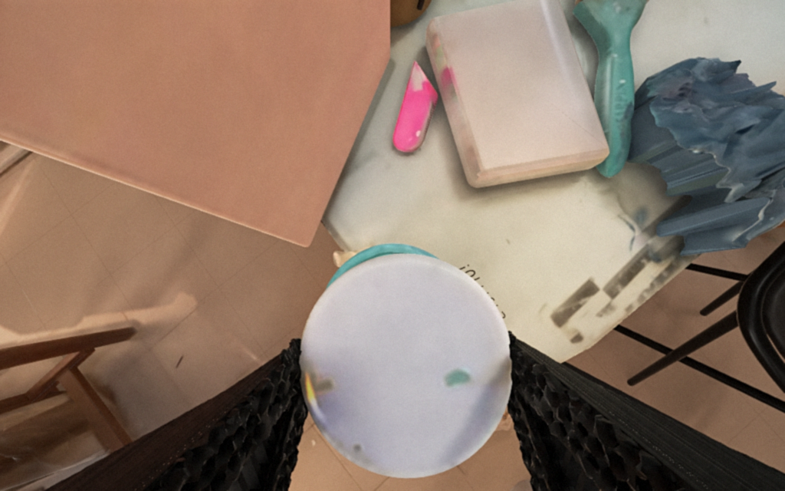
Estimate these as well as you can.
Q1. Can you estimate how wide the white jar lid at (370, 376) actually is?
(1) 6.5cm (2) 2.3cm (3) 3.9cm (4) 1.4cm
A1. 1

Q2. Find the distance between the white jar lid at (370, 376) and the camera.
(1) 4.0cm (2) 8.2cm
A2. 2

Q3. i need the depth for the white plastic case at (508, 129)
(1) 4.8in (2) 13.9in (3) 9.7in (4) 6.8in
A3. 4

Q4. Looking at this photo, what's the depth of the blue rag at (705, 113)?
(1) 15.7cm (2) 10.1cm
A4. 1

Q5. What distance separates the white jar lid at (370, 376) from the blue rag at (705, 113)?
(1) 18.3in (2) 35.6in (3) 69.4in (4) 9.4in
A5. 4

